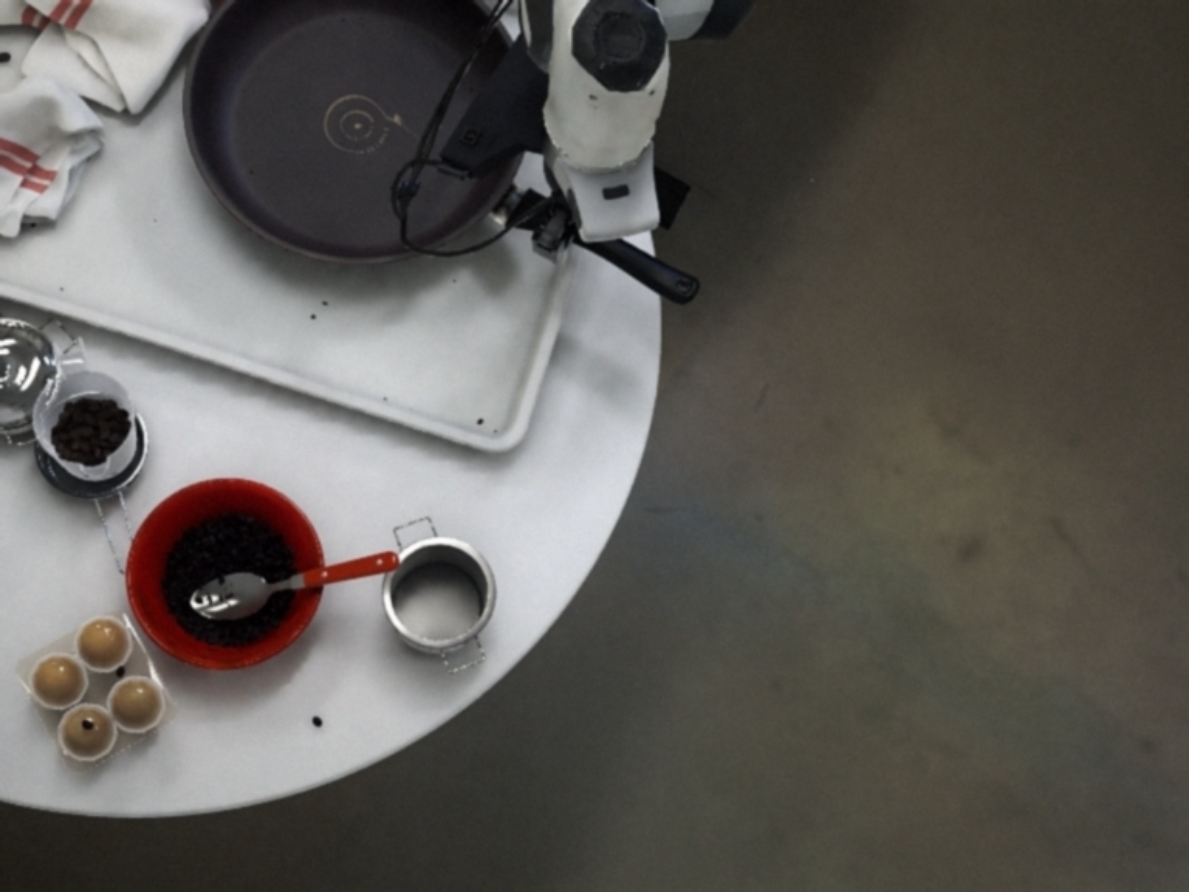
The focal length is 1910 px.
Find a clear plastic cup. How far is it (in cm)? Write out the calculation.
Location: (67, 387)
Edges: (51, 381), (126, 464)
Span in the image = √((126 - 51)² + (464 - 381)²) = 112 px
Actual span ≈ 9.8 cm
Distance from the camera = focal length · actual span / span in the image = 1910 · 9.8 / 112 = 167.1 cm
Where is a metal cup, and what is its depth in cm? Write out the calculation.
Location: (448, 601)
Edges: (382, 584), (495, 604)
Span in the image = √((495 - 382)² + (604 - 584)²) = 115 px
Actual span ≈ 9.6 cm
Distance from the camera = focal length · actual span / span in the image = 1910 · 9.6 / 115 = 159.4 cm
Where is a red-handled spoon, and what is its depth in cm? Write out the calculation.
Location: (251, 584)
Edges: (194, 608), (372, 554)
Span in the image = √((372 - 194)² + (608 - 554)²) = 186 px
Actual span ≈ 16.6 cm
Distance from the camera = focal length · actual span / span in the image = 1910 · 16.6 / 186 = 170.5 cm
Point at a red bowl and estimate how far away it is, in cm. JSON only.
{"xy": [169, 510], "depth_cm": 161.7}
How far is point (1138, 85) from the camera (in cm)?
272.6
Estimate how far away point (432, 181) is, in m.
1.77
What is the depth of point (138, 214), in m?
1.73
